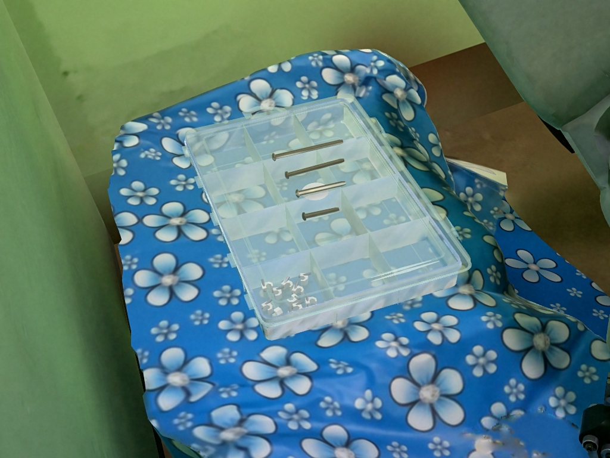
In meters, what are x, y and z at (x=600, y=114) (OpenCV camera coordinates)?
(0.165, -0.064, 0.475)

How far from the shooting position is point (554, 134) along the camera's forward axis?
54.3cm

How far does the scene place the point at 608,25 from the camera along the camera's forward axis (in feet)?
1.478

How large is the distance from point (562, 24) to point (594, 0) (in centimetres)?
2.1

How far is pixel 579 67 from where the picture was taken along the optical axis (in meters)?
0.465

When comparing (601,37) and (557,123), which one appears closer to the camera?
(601,37)

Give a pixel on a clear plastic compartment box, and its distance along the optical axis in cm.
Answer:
[328, 282], 72.9 cm

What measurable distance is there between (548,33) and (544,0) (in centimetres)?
1.8

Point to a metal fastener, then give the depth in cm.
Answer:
[296, 151], 86.2 cm

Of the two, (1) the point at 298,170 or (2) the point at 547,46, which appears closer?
(2) the point at 547,46

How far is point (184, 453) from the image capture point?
667 mm

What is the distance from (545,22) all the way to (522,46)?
1.9 centimetres

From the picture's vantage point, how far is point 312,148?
86.6cm

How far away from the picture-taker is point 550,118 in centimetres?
49.1

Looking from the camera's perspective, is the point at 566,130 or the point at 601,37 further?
the point at 566,130

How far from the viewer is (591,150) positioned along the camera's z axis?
0.481 m

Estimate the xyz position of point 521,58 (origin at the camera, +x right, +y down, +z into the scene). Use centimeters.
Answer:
(12.3, -9.7, 48.5)

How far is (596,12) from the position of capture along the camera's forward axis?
1.487 feet
